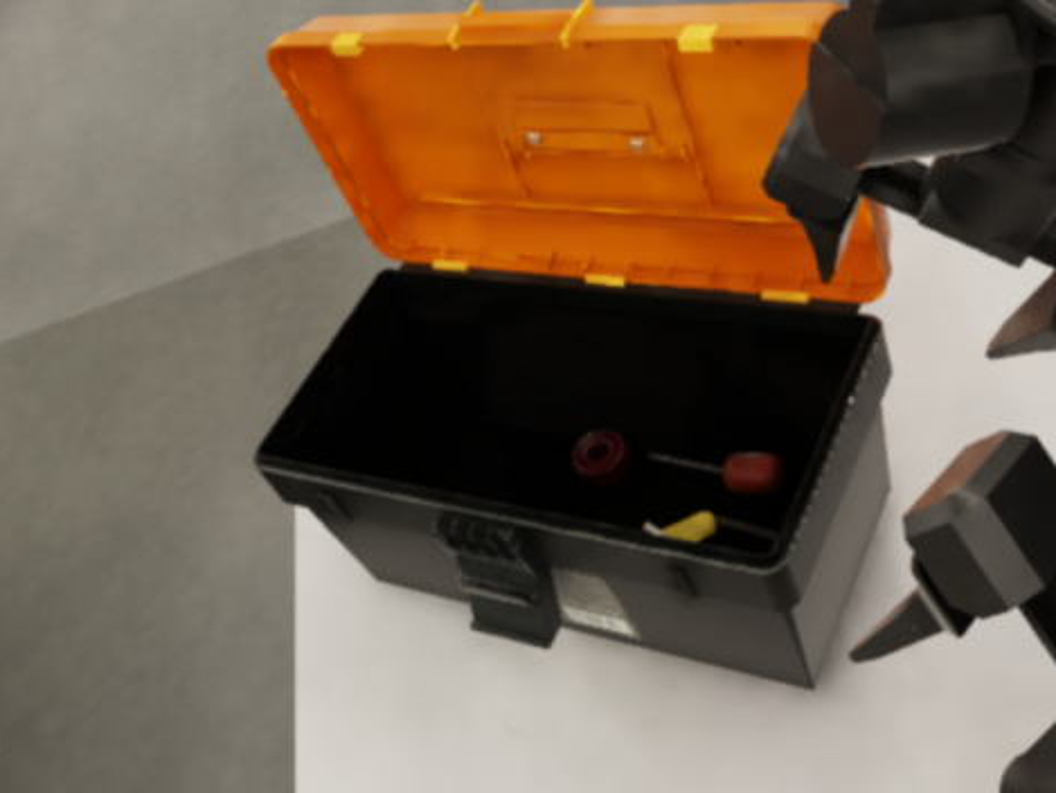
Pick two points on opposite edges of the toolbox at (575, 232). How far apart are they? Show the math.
Actual size ≈ 36.7 cm
Opposite edges: (569, 628), (580, 6)
Size in pixels = sqrt((580 - 569)^2 + (628 - 6)^2) = 622 px
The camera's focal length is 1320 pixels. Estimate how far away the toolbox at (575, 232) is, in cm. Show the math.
Depth = focal length * actual size / size in pixels = 1320 * 36.7 / 622 = 77.9 cm
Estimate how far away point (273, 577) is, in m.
2.043
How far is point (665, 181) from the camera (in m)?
0.792
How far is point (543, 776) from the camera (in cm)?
79.2
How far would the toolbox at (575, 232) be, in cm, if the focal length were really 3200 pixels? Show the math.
Depth = focal length * actual size / size in pixels = 3200 * 36.7 / 622 = 188.8 cm
